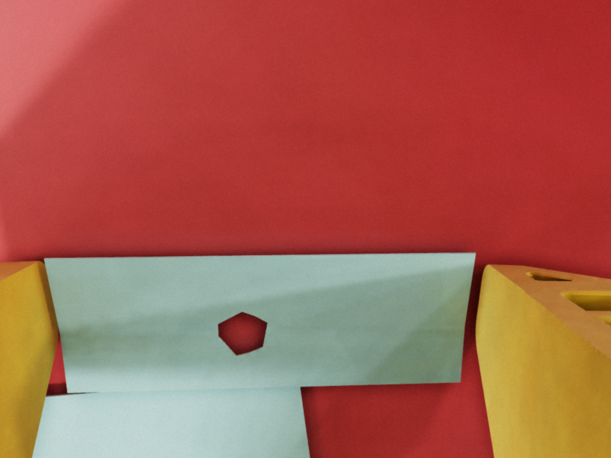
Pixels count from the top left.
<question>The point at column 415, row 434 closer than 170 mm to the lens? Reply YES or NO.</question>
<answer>YES</answer>
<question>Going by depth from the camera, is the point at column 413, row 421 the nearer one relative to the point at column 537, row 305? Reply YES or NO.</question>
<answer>NO</answer>
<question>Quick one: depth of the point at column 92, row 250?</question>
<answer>111 mm</answer>
